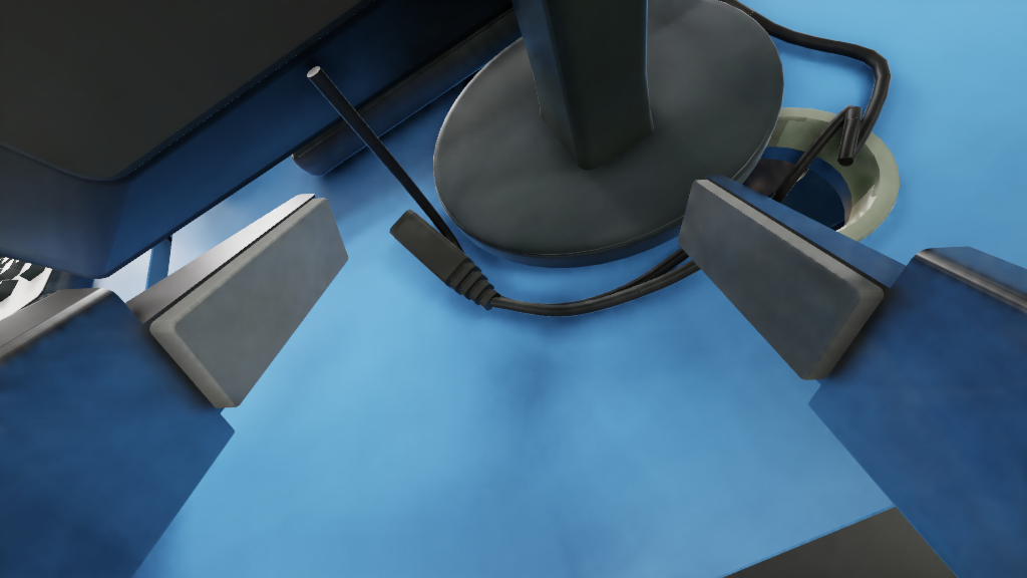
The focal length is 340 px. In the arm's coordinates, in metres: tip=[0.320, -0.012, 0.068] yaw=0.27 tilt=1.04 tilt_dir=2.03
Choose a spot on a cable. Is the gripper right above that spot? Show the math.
Cable: pixel (856, 140)
Where the gripper would land: (562, 304)
Gap right in the image ≈ 0.117 m
Gap up in the image ≈ 0.043 m
Image right, in the arm's axes = (cos(yaw), sin(yaw)) = (cos(0.27), sin(0.27)) = (0.964, 0.267)
Image up, in the arm's axes = (-sin(yaw), cos(yaw)) = (-0.267, 0.964)
Move = gap right × image right + gap up × image up = 0.117 × (0.964, 0.267) + 0.043 × (-0.267, 0.964) = (0.101, 0.073) m
New position = tip + move = (0.320, -0.012) + (0.101, 0.073) = (0.421, 0.061) m
Distance to move = √(0.101² + 0.073²) = 0.125 m
Lined up (within 0.02 m)? 0.125 ≥ 0.02, so no
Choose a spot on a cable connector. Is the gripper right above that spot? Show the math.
Cable connector: pixel (430, 249)
Where the gripper would land: (562, 304)
Gap right in the image ≈ -0.053 m
Gap up in the image ≈ 0.027 m
Image right, in the arm's axes = (cos(yaw), sin(yaw)) = (cos(0.27), sin(0.27)) = (0.964, 0.267)
Image up, in the arm's axes = (-sin(yaw), cos(yaw)) = (-0.267, 0.964)
Move = gap right × image right + gap up × image up = -0.053 × (0.964, 0.267) + 0.027 × (-0.267, 0.964) = (-0.058, 0.012) m
New position = tip + move = (0.320, -0.012) + (-0.058, 0.012) = (0.262, 0.000) m
Distance to move = √((-0.058)² + 0.012²) = 0.059 m
Lined up (within 0.02 m)? 0.059 ≥ 0.02, so no
